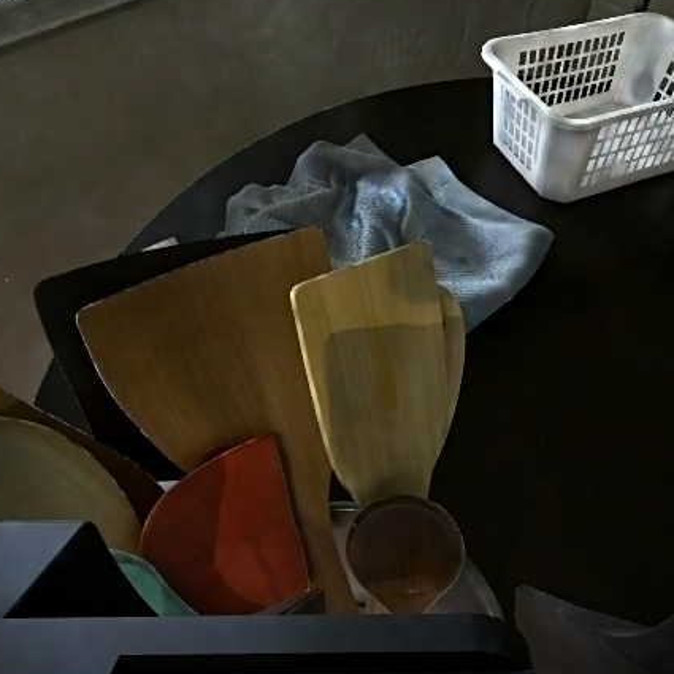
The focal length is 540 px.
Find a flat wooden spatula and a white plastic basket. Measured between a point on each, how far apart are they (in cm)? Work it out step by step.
Flat wooden spatula: at (371, 443), depth ≈ 19.1 cm
White plastic basket: at (584, 137), depth ≈ 56.0 cm
Difference in the image plane ≈ 31.3 cm
Depth difference = 56.0 − 19.1 = 36.9 cm
Distance = √(difference in the image plane² + depth difference²) = √(31.3² + 36.9²) = 48.4 cm
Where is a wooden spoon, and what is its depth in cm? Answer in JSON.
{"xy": [427, 546], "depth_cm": 21.1}
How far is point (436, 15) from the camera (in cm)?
130.9
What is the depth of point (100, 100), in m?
0.78
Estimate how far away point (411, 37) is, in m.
1.27
